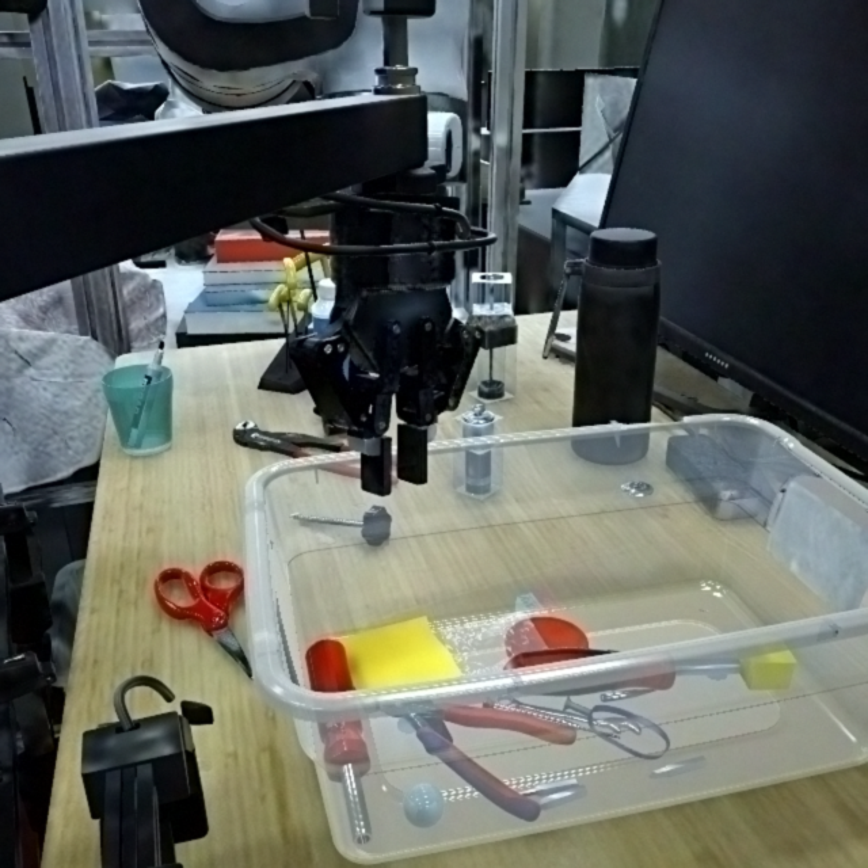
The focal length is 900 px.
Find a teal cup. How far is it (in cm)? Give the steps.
Position in the image: (134, 404)
Endpoints: (134, 364), (151, 454)
Apparent span = √((151 − 134)² + (454 − 364)²) = 92 px
Physical span ≈ 10.5 cm
Distance = focal length × physical span ÷ apparent span = 900 × 10.5 ÷ 92 = 102.7 cm
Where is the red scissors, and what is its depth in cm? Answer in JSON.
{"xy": [225, 597], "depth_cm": 71.0}
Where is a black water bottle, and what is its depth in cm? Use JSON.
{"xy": [628, 318], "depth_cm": 86.9}
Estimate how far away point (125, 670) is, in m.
0.649
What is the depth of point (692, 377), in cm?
117.1
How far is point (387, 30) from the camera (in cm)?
34.7
